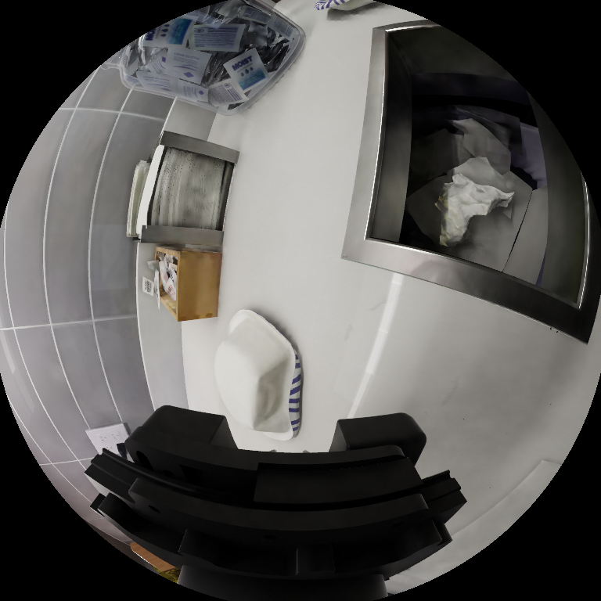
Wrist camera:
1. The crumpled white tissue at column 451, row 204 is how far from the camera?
Depth: 8.0 inches.
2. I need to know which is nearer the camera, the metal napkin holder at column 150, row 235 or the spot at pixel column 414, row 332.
The spot at pixel column 414, row 332 is the nearer one.
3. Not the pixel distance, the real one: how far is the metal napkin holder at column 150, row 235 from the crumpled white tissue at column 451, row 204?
Straight line: 14.3 inches.
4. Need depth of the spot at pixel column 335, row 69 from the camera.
The depth is 5.0 inches.
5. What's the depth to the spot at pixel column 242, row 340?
The camera is 7.6 inches from the spot at pixel column 242, row 340.
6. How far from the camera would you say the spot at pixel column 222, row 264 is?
Depth: 10.6 inches.
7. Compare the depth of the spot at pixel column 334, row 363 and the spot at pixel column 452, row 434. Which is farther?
The spot at pixel column 334, row 363 is deeper.
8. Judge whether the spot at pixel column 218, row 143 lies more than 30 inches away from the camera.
Nope.
